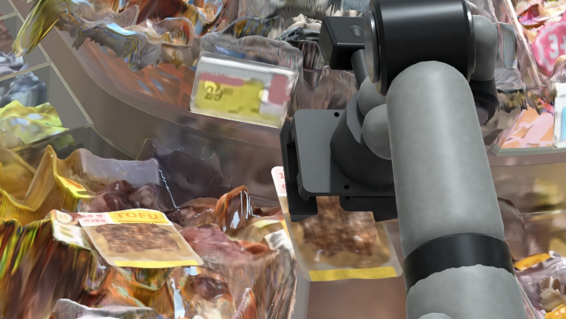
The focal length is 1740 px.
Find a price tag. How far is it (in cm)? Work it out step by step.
Position in the image: (249, 86)
Opposite edges: (193, 80), (290, 100)
Apparent size = sqrt((290 - 193)^2 + (100 - 80)^2) = 99 px
True size ≈ 8.2 cm
Depth = focal length * true size / apparent size = 1740 * 8.2 / 99 = 144.1 cm
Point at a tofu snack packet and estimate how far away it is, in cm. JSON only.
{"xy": [135, 239], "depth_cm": 137.4}
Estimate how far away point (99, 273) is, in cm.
138.8
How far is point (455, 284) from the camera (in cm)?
98.0
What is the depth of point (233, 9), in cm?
141.2
